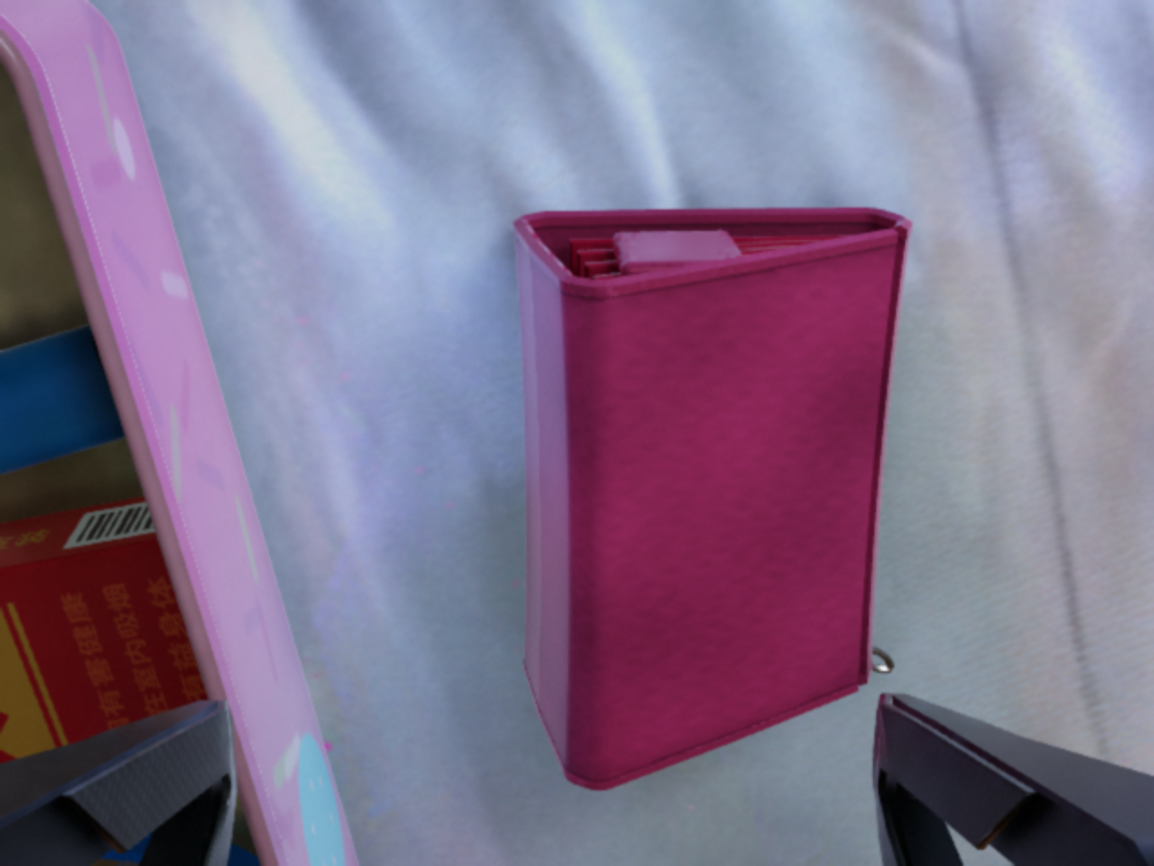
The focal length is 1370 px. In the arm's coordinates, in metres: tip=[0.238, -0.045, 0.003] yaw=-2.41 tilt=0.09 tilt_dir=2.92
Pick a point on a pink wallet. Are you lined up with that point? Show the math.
Pink wallet: at (729, 441)
Spot straight below the gripper: (543, 528)
Offset right in the picture ≈ 0.032 m
Offset up in the picture ≈ 0.021 m
Picture right, in the arm's axes = (cos(yaw), sin(yaw)) = (cos(-2.41), sin(-2.41)) = (-0.744, -0.668)
Picture up, in the arm's axes = (-sin(yaw), cos(yaw)) = (0.668, -0.744)
Move = offset right × picture right + offset up × picture up = 0.032 × (-0.744, -0.668) + 0.021 × (0.668, -0.744) = (-0.010, -0.037) m
Goal = tip + move = (0.238, -0.045) + (-0.010, -0.037) = (0.228, -0.082) m
Length of the move = √((-0.010)² + (-0.037)²) = 0.038 m
Lined up (within 0.02 m)? 0.038 ≥ 0.02, so no
